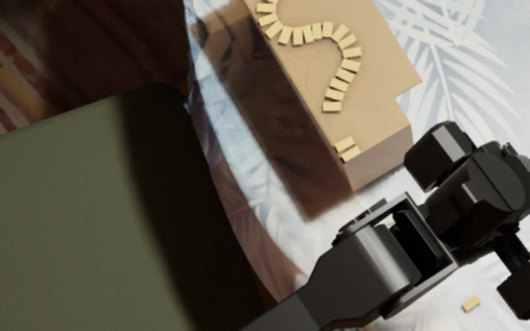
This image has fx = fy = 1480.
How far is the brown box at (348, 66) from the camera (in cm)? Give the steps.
Physical span ≈ 11.9 cm
Opposite edges: (298, 96), (396, 39)
Span in the image = √((396 − 298)² + (96 − 39)²) = 113 px
Distance from the camera = focal length × physical span ÷ span in the image = 1480 × 11.9 ÷ 113 = 155.9 cm
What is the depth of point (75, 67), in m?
2.536
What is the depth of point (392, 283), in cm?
117.2
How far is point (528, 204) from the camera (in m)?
1.256
